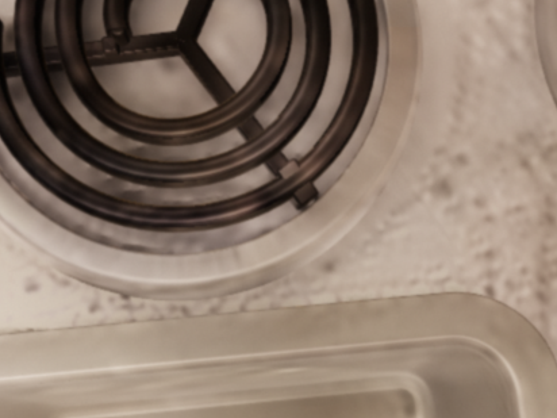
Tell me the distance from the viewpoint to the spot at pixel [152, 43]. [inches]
7.5 inches
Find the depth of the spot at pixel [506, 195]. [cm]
19.7 centimetres
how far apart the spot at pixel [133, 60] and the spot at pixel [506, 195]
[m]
0.108 metres
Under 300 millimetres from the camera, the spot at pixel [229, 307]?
yes
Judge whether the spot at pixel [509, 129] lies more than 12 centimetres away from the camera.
yes
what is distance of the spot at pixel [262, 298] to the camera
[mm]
190 millimetres
